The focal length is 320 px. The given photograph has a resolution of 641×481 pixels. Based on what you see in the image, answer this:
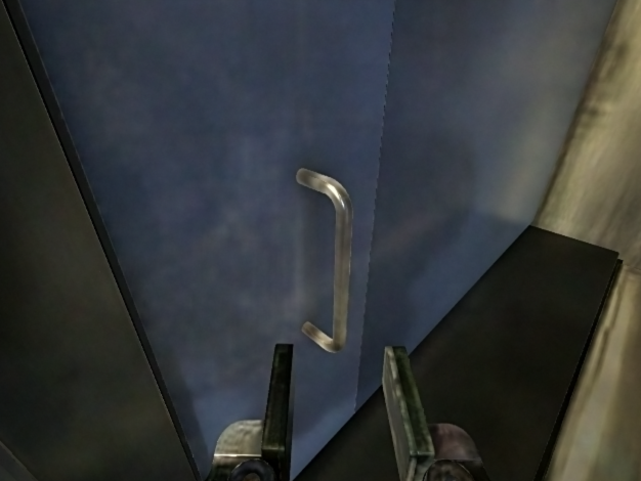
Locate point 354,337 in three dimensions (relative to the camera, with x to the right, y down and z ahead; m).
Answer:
(0.028, 0.081, 0.269)

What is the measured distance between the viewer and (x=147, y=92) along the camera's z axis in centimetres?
9.8

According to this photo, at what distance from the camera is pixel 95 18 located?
8.4 centimetres

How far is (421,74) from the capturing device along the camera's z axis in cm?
19.9

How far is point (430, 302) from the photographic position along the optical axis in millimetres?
388

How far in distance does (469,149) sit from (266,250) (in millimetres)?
235

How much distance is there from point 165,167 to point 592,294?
641mm

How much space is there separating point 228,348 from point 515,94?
0.367m

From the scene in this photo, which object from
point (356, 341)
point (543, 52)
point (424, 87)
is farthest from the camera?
point (543, 52)

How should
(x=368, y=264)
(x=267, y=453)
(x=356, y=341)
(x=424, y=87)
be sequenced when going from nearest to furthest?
(x=267, y=453) → (x=424, y=87) → (x=368, y=264) → (x=356, y=341)

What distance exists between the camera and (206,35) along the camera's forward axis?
104 millimetres

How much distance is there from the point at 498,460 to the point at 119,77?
1.317ft

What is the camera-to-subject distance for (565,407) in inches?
14.12

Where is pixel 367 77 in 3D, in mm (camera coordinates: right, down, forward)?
(24, -84, 165)

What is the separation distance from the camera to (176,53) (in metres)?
0.100

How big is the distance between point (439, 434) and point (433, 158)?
210 millimetres

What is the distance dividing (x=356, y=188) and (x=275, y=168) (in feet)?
0.214

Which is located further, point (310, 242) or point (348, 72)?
point (310, 242)

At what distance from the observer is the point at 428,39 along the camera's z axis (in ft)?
0.628

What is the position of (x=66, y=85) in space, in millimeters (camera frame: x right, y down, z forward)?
(-67, -41, 84)

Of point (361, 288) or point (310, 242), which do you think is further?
point (361, 288)

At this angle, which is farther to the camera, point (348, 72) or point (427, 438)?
point (348, 72)

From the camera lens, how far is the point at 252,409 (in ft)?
0.656
